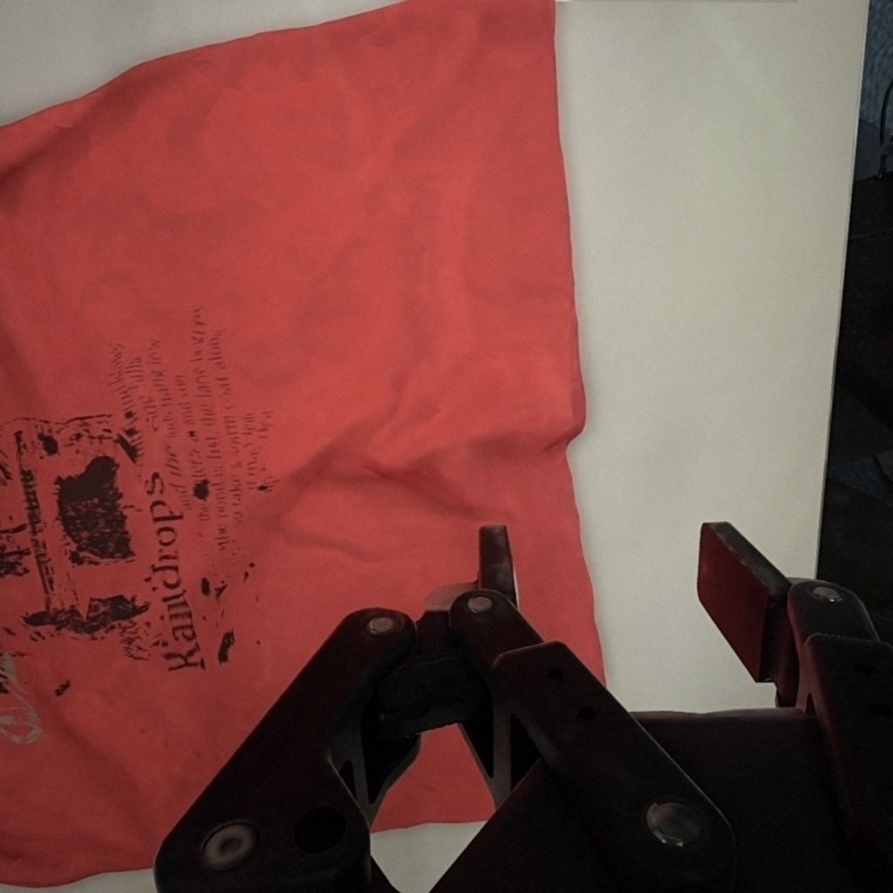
(1) gap between jaw tips and point x=57, y=569, in cm? No need to be exact.
Solution: 27 centimeters
(2) Along the gripper's forward direction, how far do the fingertips have left to point x=788, y=12, in cm? No need to be exact.
Solution: 16 centimeters
(3) side-to-side offset of point x=45, y=738 from fingertips
I need it in cm. No need to be exact.
Solution: 25 centimeters to the left
